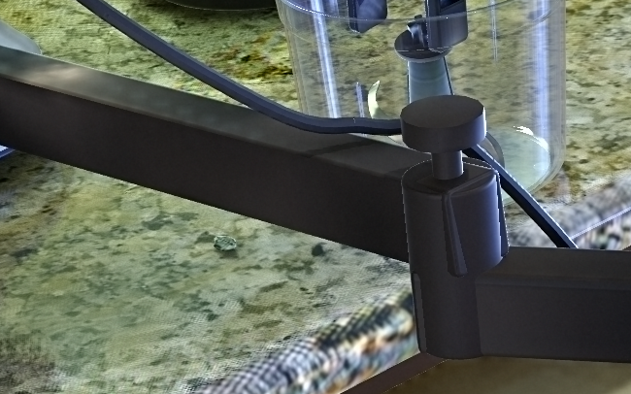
Could you tell me how far apart the point at (59, 147) and the point at (602, 30) really are?
0.77 m

Along the viewing direction, how far away is the point at (14, 254)?
1.56 m

camera to the point at (104, 28) longer than camera to the point at (200, 264)?
yes

The point at (602, 30) is how far from the camera?
1.74 m

How far does the camera sit from the point at (251, 311)?
1.48 m

